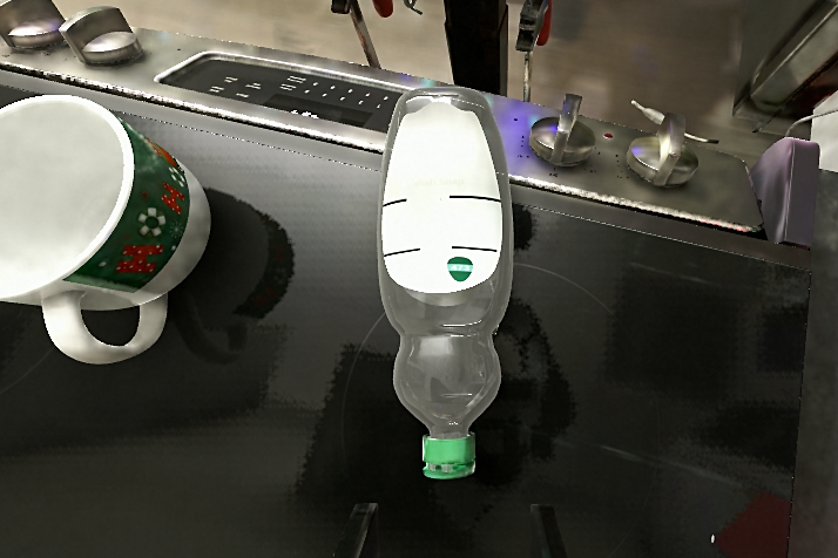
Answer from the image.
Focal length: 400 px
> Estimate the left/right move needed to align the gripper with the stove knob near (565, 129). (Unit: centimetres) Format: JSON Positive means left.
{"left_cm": -7.2}
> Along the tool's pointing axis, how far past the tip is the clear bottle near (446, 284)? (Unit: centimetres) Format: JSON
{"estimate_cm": 9.5}
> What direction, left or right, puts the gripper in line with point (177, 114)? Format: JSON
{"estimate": "left"}
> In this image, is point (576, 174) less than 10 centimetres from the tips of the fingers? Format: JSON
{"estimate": false}
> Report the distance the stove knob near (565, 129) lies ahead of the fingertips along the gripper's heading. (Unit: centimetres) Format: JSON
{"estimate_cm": 16.2}
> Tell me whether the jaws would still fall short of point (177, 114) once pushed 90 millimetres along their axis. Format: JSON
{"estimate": true}
